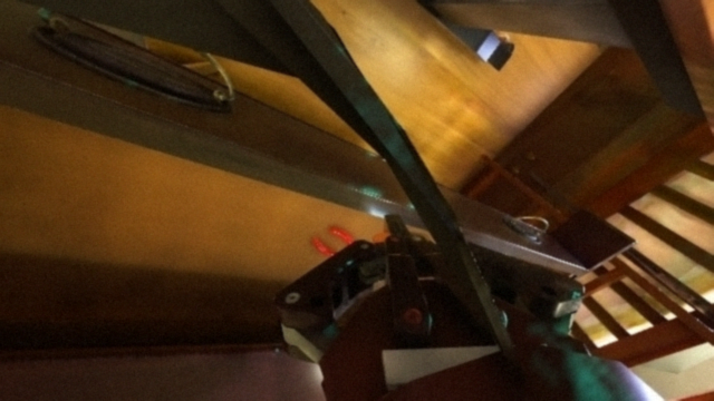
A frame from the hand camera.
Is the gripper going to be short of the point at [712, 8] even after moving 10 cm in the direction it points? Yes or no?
no

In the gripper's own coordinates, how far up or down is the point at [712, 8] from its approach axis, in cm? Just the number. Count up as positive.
+17.0

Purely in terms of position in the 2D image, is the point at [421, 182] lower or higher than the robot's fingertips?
higher

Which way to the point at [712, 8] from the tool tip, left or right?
right

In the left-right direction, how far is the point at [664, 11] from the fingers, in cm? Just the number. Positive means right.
+27.8

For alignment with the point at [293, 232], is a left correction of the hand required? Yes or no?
yes

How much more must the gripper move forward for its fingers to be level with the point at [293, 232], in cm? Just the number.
13.8

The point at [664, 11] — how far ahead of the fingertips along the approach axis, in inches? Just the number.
3.8

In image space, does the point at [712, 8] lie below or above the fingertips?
above

